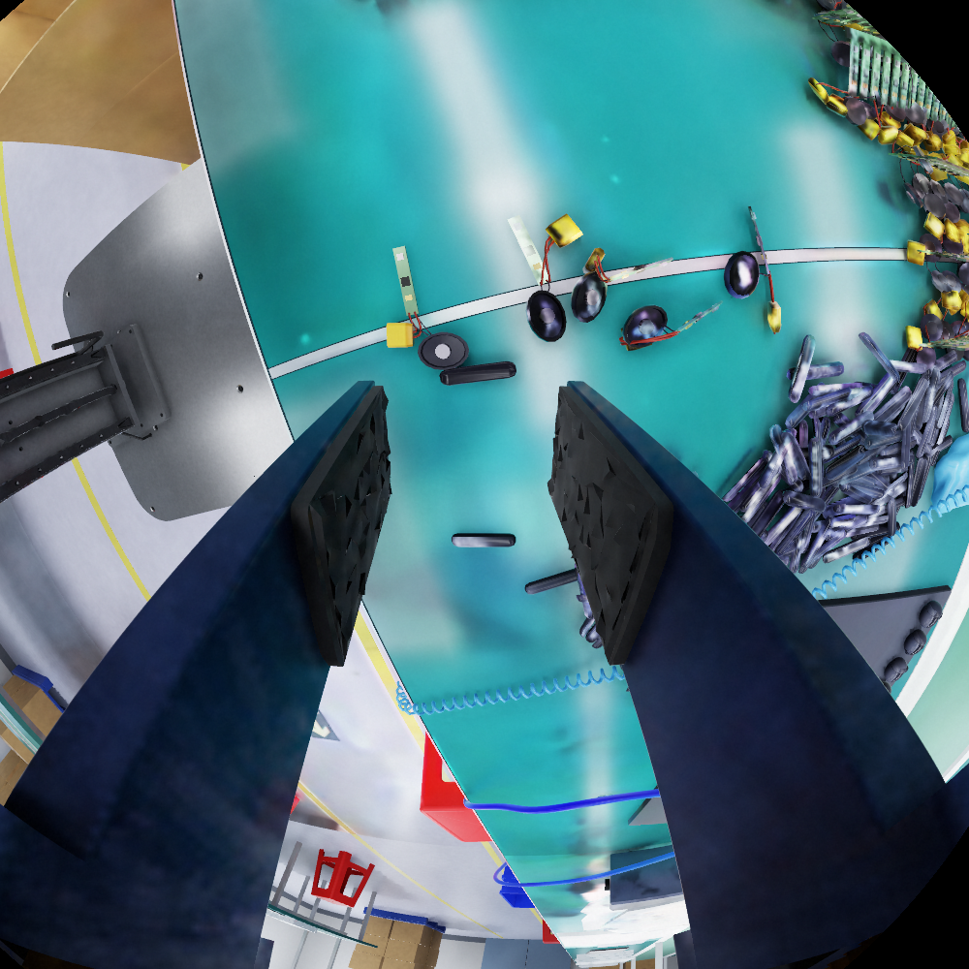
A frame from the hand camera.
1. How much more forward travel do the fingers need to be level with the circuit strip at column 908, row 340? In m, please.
0.042
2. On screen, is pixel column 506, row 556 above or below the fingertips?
below
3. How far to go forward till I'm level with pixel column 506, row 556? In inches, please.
2.8
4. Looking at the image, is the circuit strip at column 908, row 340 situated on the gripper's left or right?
right
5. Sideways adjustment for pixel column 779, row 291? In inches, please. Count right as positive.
+4.8
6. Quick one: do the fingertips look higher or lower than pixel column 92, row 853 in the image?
higher
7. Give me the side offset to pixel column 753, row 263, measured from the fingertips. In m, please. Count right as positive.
+0.103
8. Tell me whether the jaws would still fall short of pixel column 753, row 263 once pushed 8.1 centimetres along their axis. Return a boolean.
false
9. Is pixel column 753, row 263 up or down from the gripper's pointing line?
up
